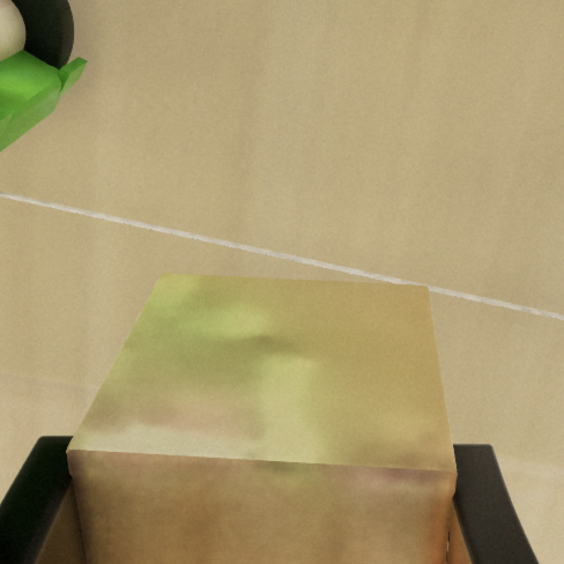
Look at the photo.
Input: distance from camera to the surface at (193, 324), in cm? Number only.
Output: 13
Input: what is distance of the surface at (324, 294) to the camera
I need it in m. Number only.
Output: 0.14
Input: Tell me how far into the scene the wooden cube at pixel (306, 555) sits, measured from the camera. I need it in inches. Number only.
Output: 4
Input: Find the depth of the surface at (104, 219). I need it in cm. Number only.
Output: 19
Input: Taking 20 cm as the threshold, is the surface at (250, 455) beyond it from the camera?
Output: Nope
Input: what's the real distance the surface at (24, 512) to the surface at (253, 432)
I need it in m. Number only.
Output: 0.03
